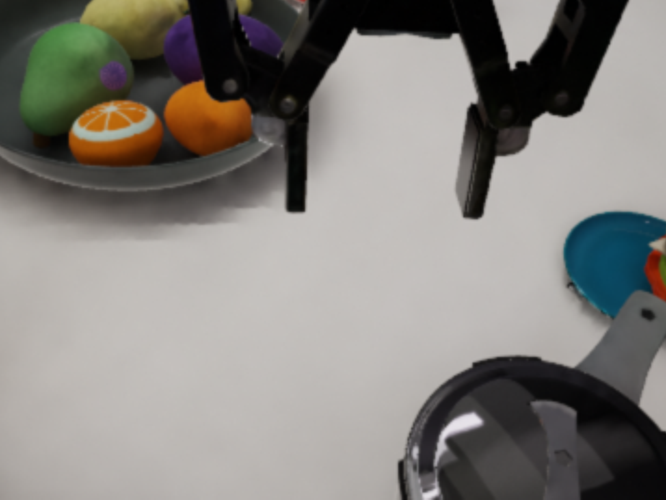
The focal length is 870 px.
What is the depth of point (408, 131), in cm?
62.2
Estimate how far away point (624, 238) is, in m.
0.557
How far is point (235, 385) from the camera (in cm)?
45.3
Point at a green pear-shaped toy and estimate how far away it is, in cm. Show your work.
Pixel: (92, 77)
Opposite edges: (20, 104), (120, 45)
Size in the image = √((120 − 20)² + (104 − 45)²) = 116 px
Actual size ≈ 7.4 cm
Depth = focal length × actual size ÷ size in the image = 870 × 7.4 ÷ 116 = 55.5 cm
